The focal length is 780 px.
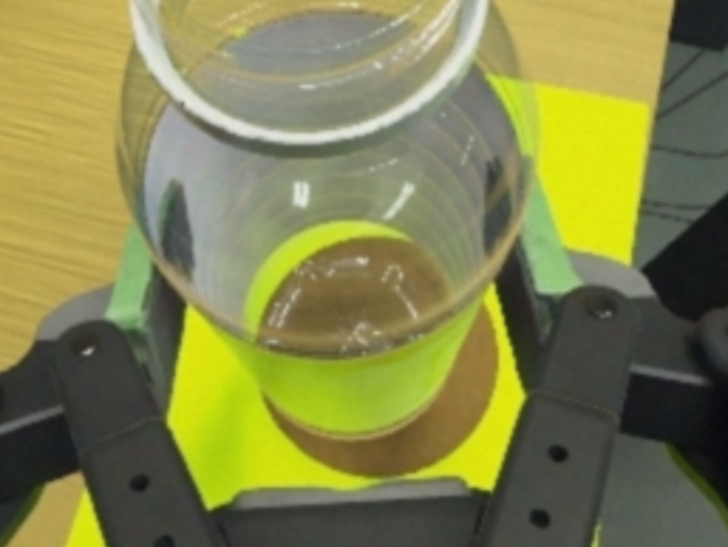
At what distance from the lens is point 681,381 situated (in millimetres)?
114

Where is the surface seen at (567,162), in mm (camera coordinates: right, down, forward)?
(80, -45, 312)

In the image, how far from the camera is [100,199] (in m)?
0.437

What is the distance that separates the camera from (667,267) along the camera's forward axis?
34.21 inches

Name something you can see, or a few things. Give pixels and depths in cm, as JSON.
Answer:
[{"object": "clear plastic bottle", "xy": [281, 205], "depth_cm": 9.3}]

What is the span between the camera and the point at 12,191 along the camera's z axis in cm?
43.9

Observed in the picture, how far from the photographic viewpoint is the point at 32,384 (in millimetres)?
118

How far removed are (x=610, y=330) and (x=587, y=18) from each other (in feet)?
1.331

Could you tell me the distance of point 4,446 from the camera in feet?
0.374

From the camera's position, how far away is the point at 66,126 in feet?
1.479

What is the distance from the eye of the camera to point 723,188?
1.255 metres

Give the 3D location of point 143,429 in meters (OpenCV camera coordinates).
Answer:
(-0.029, 0.020, 0.100)
